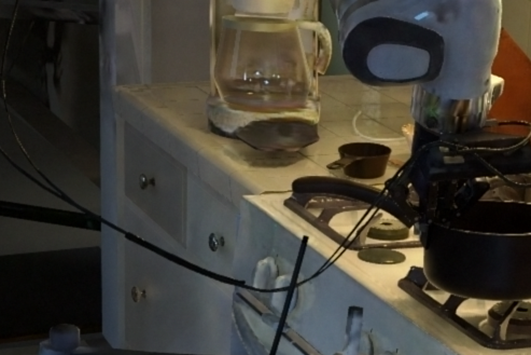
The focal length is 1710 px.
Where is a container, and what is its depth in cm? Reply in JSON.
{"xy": [270, 69], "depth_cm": 287.7}
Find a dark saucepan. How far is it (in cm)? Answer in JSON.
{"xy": [505, 235], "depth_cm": 201.9}
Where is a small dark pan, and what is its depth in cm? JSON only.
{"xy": [362, 166], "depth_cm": 267.9}
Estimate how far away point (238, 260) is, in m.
2.573
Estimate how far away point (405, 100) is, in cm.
325.9
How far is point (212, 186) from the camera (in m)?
2.798
